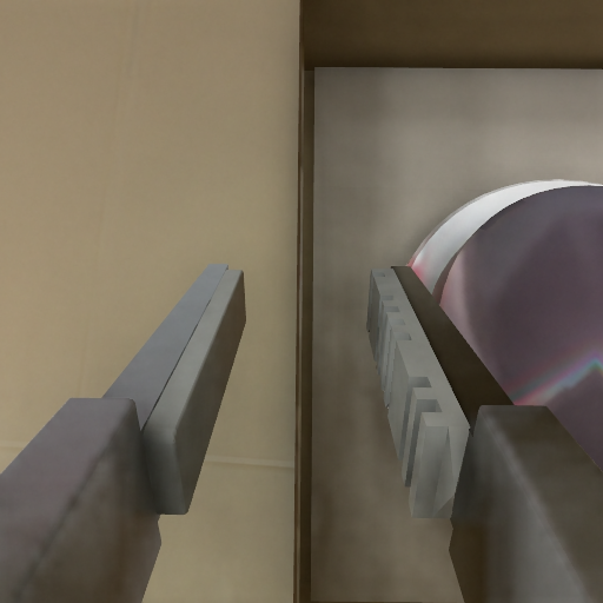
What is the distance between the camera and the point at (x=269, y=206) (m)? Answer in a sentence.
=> The range from the camera to the point at (x=269, y=206) is 0.134 m.
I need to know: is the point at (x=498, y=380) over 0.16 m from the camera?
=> Nope.
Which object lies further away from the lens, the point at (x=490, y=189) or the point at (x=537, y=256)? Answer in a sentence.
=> Comparing the point at (x=537, y=256) and the point at (x=490, y=189), the more distant object is the point at (x=490, y=189).
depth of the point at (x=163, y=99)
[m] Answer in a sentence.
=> The z-distance from the camera to the point at (x=163, y=99) is 0.139 m.
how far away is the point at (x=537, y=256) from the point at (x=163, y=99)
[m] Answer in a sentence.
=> Going straight from the point at (x=163, y=99) to the point at (x=537, y=256) covers 0.119 m.
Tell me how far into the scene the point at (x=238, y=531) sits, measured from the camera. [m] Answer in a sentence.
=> The z-distance from the camera to the point at (x=238, y=531) is 0.119 m.
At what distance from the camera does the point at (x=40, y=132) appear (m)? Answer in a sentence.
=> The z-distance from the camera to the point at (x=40, y=132) is 0.138 m.
